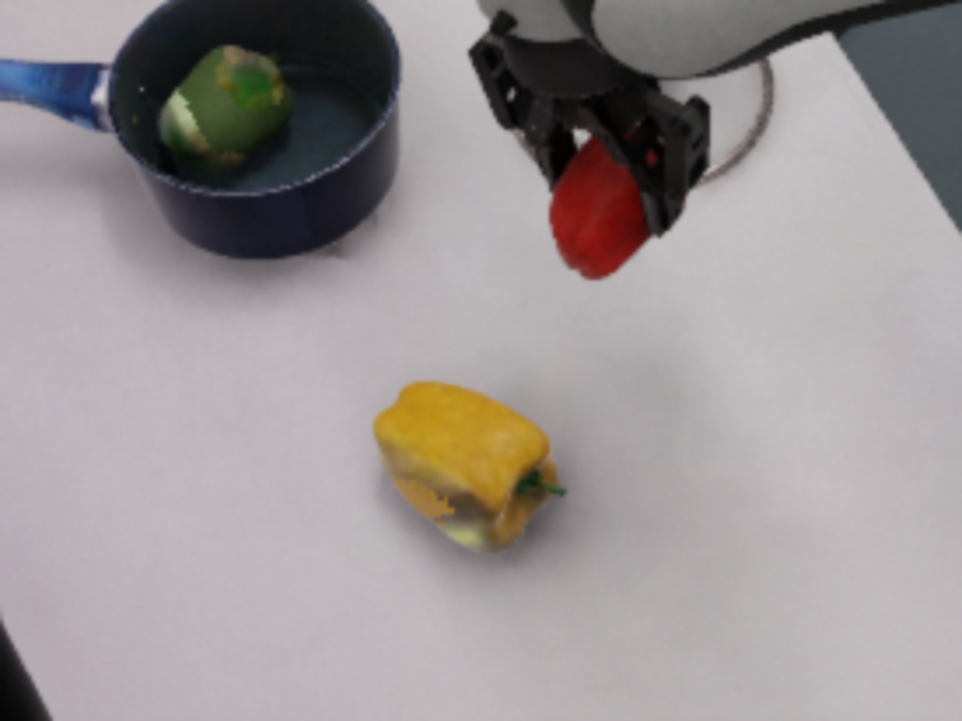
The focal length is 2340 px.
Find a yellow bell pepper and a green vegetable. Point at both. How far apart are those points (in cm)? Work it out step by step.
Yellow bell pepper: pixel (505, 463), depth: about 124.7 cm
Green vegetable: pixel (253, 106), depth: about 142.1 cm
Offset across the image: about 25.5 cm
Depth offset = 142.1 - 124.7 = 17.4 cm
Distance = sqrt(offset across the image^2 + depth offset^2) = sqrt(25.5^2 + 17.4^2) = 30.9 cm
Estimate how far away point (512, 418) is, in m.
1.27
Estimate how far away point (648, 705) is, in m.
1.23
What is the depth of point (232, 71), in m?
1.42
